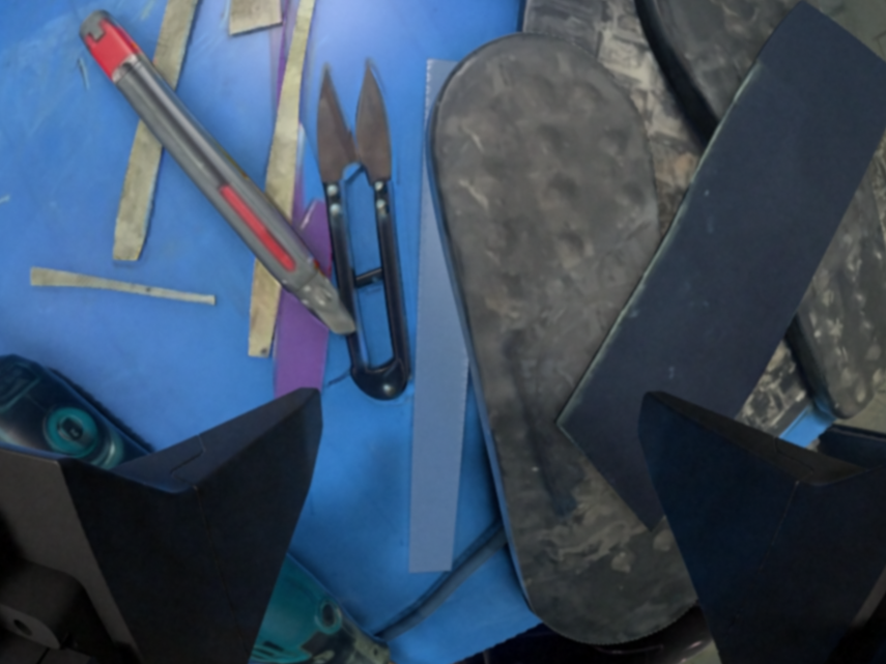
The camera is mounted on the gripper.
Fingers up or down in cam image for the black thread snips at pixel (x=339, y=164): up
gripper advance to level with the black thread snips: 78 mm
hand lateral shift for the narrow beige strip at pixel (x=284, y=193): 63 mm to the left
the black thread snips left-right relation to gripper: left
